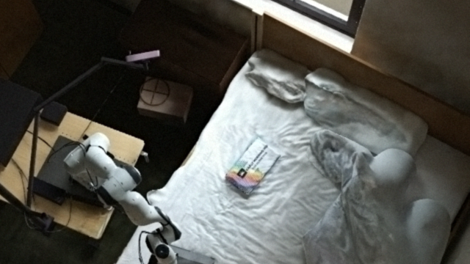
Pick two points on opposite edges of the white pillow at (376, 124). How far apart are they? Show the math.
Actual span ≈ 69.1 cm
Opposite edges: (305, 87), (419, 146)
Apparent span = √((419 − 305)² + (146 − 87)²) = 128 px
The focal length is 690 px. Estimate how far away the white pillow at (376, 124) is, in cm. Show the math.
Depth = focal length × actual span ÷ apparent span = 690 × 69.1 ÷ 128 = 372.5 cm
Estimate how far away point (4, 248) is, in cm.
450.2
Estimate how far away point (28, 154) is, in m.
3.797
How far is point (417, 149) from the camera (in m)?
3.789
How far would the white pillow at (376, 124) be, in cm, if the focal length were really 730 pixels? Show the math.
Depth = focal length × actual span ÷ apparent span = 730 × 69.1 ÷ 128 = 394.1 cm
